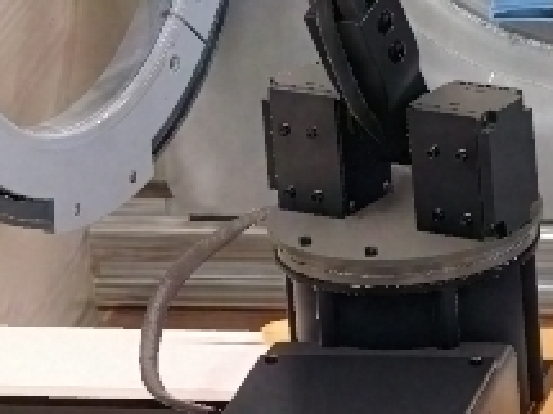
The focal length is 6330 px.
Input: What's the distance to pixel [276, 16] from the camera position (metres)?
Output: about 2.62 meters
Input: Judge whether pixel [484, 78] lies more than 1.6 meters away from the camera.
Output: yes
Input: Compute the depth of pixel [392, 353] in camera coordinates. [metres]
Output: about 2.24 meters
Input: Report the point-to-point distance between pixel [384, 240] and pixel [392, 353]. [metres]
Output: about 0.04 meters
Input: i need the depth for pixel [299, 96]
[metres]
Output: about 2.26 meters
